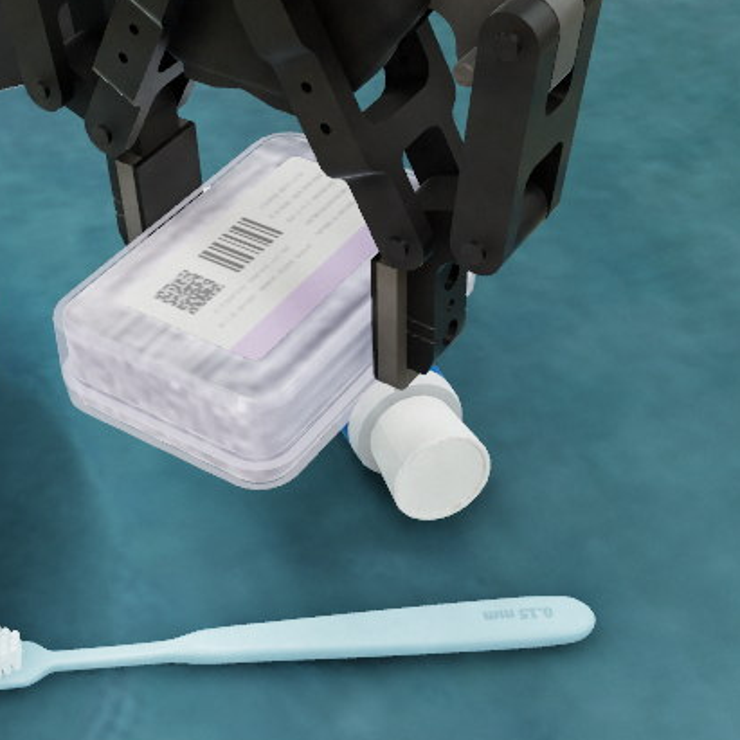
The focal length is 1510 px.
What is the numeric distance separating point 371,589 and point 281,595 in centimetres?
2.7

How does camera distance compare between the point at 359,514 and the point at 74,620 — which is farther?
the point at 359,514

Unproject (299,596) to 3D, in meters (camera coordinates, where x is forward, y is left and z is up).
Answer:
(0.445, 0.021, -0.068)

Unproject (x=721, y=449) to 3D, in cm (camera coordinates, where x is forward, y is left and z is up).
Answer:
(48.9, -11.2, -2.6)

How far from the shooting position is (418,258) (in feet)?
1.025

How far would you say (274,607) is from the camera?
442 millimetres

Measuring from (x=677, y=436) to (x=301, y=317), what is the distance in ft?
0.658

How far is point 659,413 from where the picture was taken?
1.647 feet

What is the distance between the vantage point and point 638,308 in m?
0.542

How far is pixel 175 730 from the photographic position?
41.0cm

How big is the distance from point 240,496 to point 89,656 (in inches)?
3.06

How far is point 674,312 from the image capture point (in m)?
0.540

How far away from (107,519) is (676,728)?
183 mm

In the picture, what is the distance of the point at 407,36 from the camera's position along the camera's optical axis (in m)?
0.302

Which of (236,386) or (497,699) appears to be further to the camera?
(497,699)

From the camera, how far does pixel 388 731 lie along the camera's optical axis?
410 millimetres

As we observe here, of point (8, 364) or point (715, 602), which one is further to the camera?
point (8, 364)

